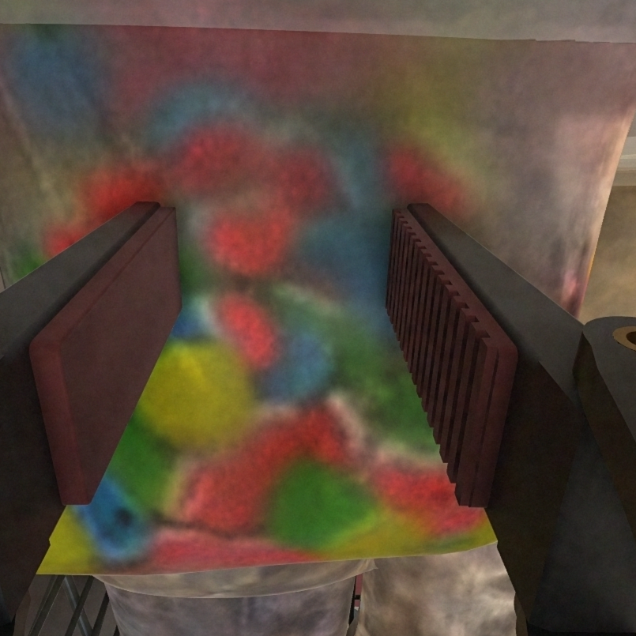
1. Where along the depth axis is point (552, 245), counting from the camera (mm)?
125
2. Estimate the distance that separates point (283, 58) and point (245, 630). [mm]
248
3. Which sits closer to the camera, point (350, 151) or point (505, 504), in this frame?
point (505, 504)
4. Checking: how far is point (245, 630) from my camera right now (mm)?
259
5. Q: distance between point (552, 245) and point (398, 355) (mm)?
41
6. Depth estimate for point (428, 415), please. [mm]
83
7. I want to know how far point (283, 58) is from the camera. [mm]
109
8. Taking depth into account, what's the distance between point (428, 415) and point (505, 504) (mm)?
23
